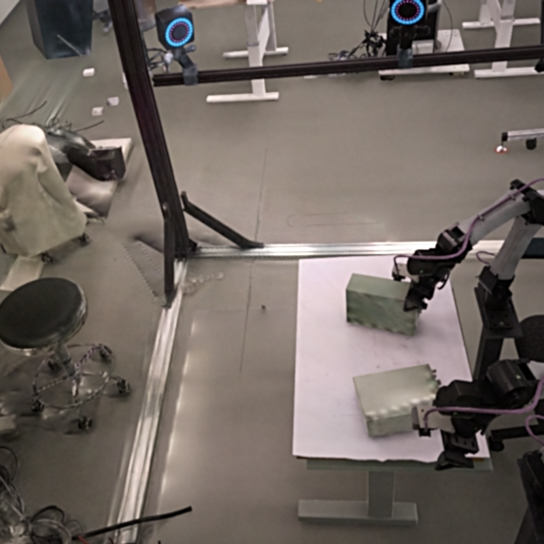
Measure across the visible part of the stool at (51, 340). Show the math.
True size ~ 62.5 cm
Edge pixels: (24, 284), (92, 421)
Apparent size = sqrt((92 - 24)**2 + (421 - 284)**2) = 153 px
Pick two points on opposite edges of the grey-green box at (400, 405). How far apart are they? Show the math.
True size ~ 17.0 cm
Edge pixels: (394, 369), (405, 431)
Apparent size = sqrt((405 - 394)**2 + (431 - 369)**2) = 63 px
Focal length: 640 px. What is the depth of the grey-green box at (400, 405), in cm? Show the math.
Distance = focal length * true size / apparent size = 640 * 17.0 / 63 = 172.7 cm
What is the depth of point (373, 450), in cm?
170.2
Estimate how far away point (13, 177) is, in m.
2.992
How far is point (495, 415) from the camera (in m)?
1.211
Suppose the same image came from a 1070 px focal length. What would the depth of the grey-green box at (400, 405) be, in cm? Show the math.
Distance = focal length * true size / apparent size = 1070 * 17.0 / 63 = 288.7 cm
